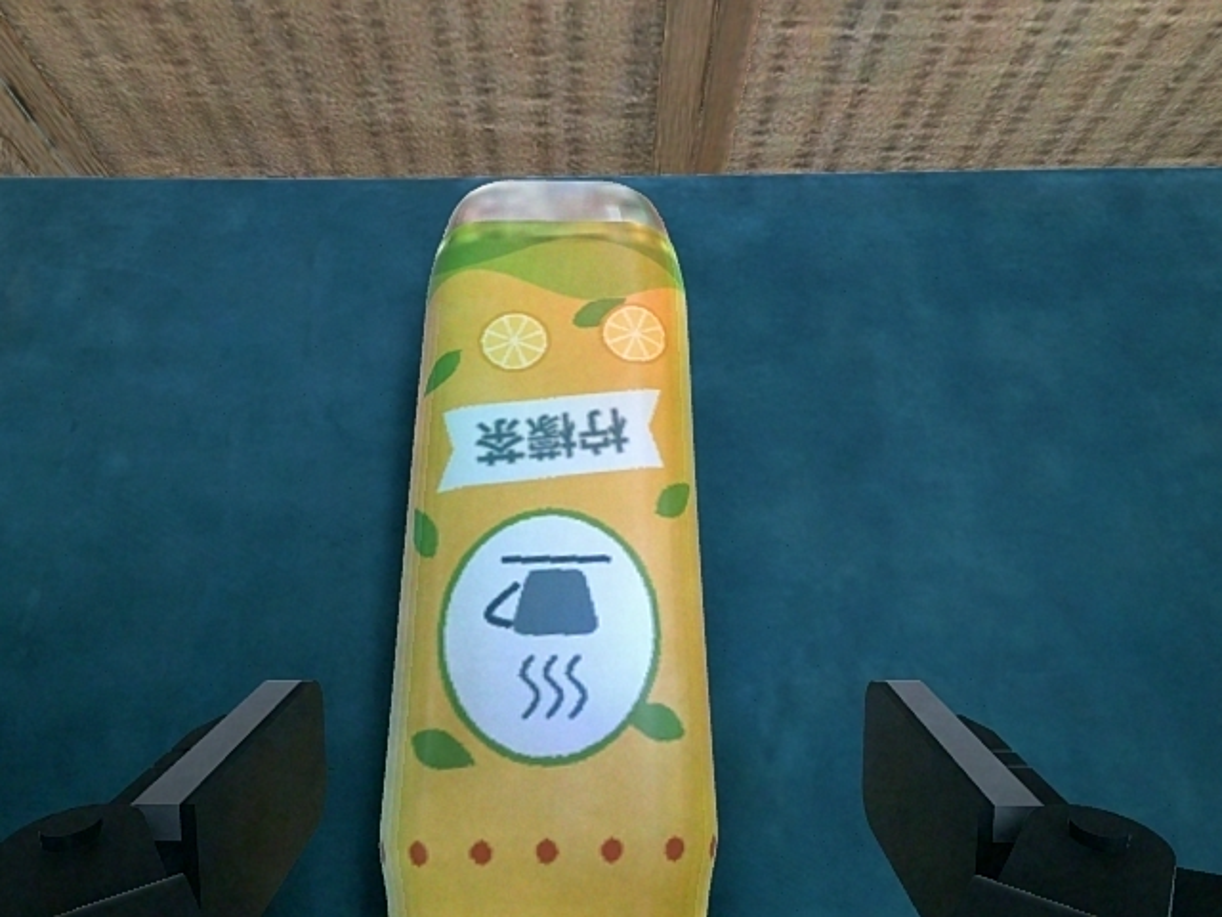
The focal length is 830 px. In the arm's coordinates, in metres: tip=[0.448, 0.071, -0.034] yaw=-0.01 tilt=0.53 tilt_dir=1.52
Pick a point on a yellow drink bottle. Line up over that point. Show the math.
Yellow drink bottle: pixel (514, 411)
Going straight down, the gripper lands at: (593, 739)
Gap right in the picture ≈ -0.017 m
Gap up in the picture ≈ 0.062 m
Picture right, in the arm's axes = (cos(yaw), sin(yaw)) = (cos(-0.01), sin(-0.01)) = (1.000, -0.010)
Picture up, in the arm's axes = (-sin(yaw), cos(yaw)) = (0.010, 1.000)
Move = gap right · picture right + gap up · picture up = -0.017 · (1.000, -0.010) + 0.062 · (0.010, 1.000) = (-0.016, 0.062) m
Goal = tip + move = (0.448, 0.071) + (-0.016, 0.062) = (0.432, 0.133) m
Length of the move = √((-0.016)² + 0.062²) = 0.064 m
Lined up before moving (within 0.02 m)? 0.064 ≥ 0.02, so no
